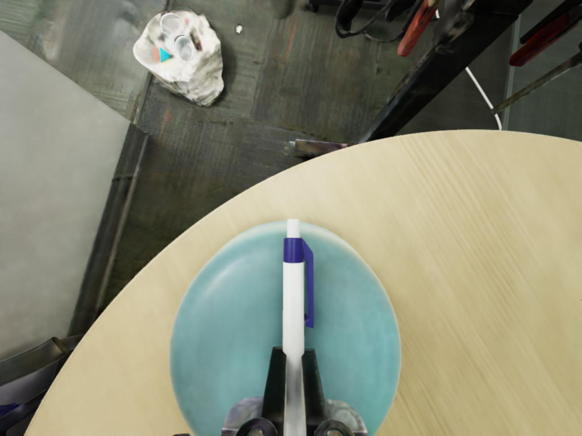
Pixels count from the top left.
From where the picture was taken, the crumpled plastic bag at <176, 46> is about 836 mm away.
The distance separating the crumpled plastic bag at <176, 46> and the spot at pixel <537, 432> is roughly 1369 mm.
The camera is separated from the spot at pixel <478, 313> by 175 mm.
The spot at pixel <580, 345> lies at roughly 173 mm from the camera.
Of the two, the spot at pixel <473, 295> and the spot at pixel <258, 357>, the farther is the spot at pixel <473, 295>.
